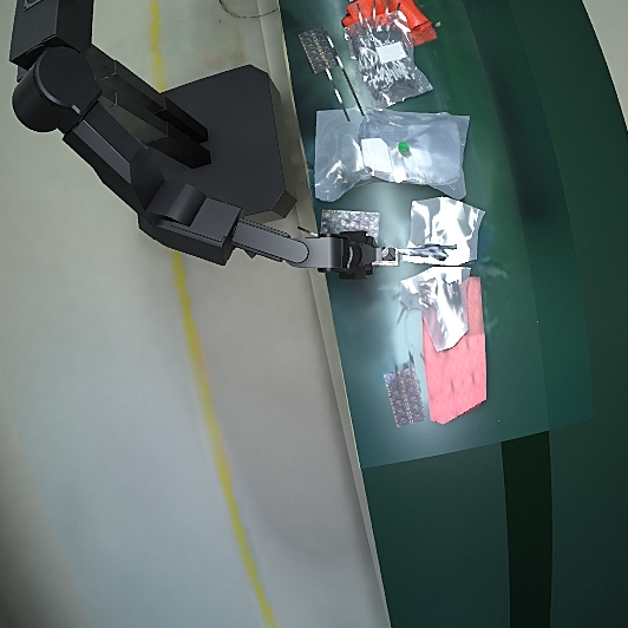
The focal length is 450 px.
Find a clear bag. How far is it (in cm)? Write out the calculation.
Location: (445, 221)
Edges: (410, 226), (478, 238)
Span in pixels = sqrt((478 - 410)^2 + (238 - 226)^2) = 69 px
Actual span ≈ 15.6 cm
Distance from the camera = focal length * actual span / span in pixels = 450 * 15.6 / 69 = 101.7 cm
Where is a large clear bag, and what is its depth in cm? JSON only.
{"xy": [384, 148], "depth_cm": 95.0}
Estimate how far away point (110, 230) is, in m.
1.89
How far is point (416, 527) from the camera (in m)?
1.08
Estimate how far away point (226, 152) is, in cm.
154.9
